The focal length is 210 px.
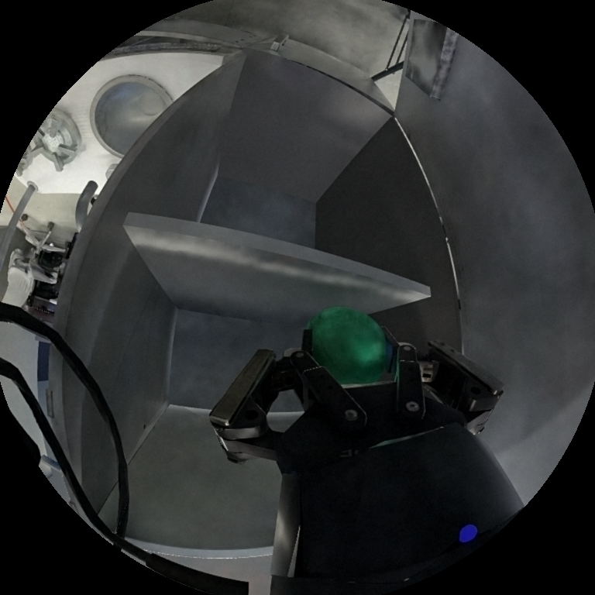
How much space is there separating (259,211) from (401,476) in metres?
0.45

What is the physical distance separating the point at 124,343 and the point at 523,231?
10.25 inches

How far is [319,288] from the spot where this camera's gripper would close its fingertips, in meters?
0.04

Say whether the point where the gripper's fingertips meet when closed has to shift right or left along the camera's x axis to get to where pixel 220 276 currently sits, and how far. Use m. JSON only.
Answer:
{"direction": "left", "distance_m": 0.097}

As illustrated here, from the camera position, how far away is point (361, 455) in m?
0.04

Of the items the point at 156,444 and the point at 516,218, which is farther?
the point at 156,444

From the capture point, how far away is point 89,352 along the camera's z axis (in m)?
0.07

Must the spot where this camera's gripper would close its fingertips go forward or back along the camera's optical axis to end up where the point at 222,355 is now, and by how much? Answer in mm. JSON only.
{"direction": "forward", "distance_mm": 148}

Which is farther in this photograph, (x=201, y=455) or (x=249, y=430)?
(x=201, y=455)

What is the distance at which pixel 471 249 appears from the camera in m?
0.12

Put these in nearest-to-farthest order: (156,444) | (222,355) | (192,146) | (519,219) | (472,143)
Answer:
(519,219) → (472,143) → (156,444) → (192,146) → (222,355)

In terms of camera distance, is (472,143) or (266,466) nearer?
(472,143)

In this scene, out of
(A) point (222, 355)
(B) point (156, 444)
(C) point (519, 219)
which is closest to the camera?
(C) point (519, 219)

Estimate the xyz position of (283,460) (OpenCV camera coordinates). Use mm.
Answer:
(-5, 57, 59)

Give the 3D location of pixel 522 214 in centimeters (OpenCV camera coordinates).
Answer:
(12.9, -4.7, 6.6)

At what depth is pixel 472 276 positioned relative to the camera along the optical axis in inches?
4.91

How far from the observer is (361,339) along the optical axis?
13.1 cm

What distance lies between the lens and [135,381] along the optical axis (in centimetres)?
13.1

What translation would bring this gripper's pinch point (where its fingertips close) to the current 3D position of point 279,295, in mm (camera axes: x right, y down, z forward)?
(-55, -35, 27)

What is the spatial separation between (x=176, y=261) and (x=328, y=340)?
0.12 meters

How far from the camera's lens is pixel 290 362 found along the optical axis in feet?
0.41

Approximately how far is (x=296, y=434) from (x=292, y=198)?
470mm

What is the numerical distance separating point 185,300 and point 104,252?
0.587ft

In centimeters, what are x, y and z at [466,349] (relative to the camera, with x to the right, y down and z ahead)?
(13.2, 4.1, 12.6)

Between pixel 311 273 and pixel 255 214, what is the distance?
1.032 feet

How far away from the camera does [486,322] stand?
0.11m

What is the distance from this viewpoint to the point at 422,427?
0.06m
